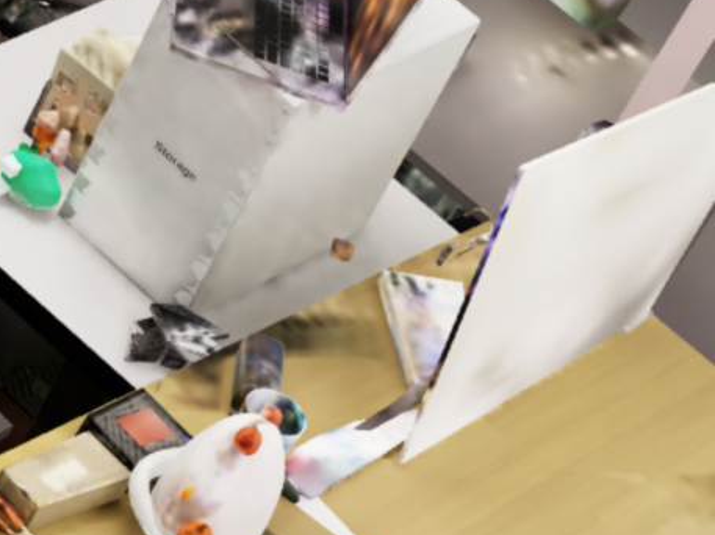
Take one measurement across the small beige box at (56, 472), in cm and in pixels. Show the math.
Actual size ≈ 8.7 cm
Endpoints: (47, 449), (74, 513)
Size in the image = √((74 - 47)² + (513 - 449)²) = 69 px
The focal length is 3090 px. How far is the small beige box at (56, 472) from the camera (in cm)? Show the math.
Depth = focal length × actual size / size in the image = 3090 × 8.7 / 69 = 389.6 cm
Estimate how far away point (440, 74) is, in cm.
453.6
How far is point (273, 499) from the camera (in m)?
3.796
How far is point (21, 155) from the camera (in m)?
4.427
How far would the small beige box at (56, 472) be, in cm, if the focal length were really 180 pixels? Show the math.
Depth = focal length × actual size / size in the image = 180 × 8.7 / 69 = 22.7 cm
